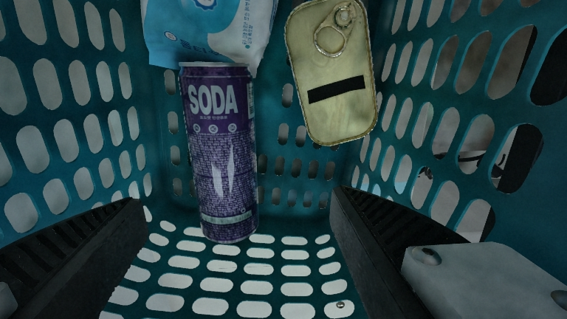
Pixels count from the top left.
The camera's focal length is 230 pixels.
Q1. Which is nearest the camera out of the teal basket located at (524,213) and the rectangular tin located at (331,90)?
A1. The teal basket.

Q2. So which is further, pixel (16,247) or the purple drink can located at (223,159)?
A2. The purple drink can located at (223,159).

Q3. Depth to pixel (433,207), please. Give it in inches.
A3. 17 inches.

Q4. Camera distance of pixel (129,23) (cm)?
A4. 18 centimeters.

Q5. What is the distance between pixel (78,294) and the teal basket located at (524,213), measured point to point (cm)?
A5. 15 centimeters.

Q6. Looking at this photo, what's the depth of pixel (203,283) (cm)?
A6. 32 centimeters.

